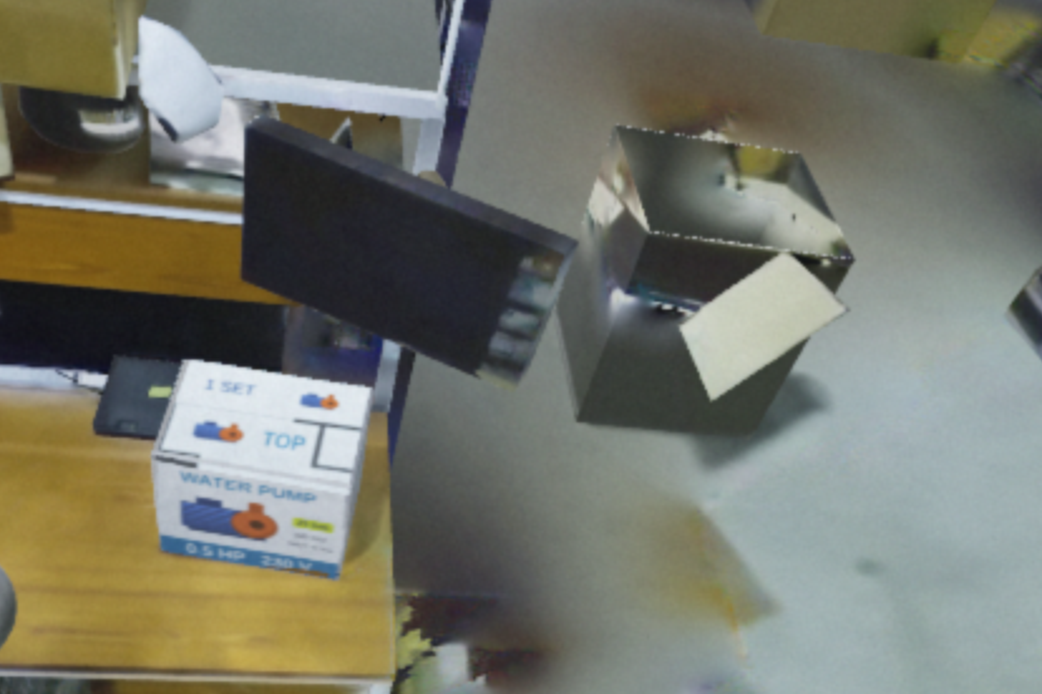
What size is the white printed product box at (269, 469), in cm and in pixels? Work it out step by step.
Physical span ≈ 29.8 cm
Opposite edges: (151, 450), (359, 485)
Span in pixels = √((359 − 151)² + (485 − 450)²) = 211 px
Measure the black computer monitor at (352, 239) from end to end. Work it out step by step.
Physical span ≈ 44.2 cm
Opposite edges: (244, 196), (548, 317)
Span in pixels = √((548 − 244)² + (317 − 196)²) = 327 px
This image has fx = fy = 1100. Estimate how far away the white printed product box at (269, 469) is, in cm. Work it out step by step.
Distance = focal length × physical span / span in pixels = 1100 × 29.8 / 211 = 155.4 cm
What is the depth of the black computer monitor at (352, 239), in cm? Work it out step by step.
Distance = focal length × physical span / span in pixels = 1100 × 44.2 / 327 = 148.7 cm
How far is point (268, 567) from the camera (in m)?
1.734
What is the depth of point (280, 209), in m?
1.469
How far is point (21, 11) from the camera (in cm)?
129.6
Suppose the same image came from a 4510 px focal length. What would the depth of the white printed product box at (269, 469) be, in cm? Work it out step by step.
Distance = focal length × physical span / span in pixels = 4510 × 29.8 / 211 = 637.0 cm
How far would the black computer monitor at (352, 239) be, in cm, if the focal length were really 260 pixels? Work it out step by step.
Distance = focal length × physical span / span in pixels = 260 × 44.2 / 327 = 35.1 cm
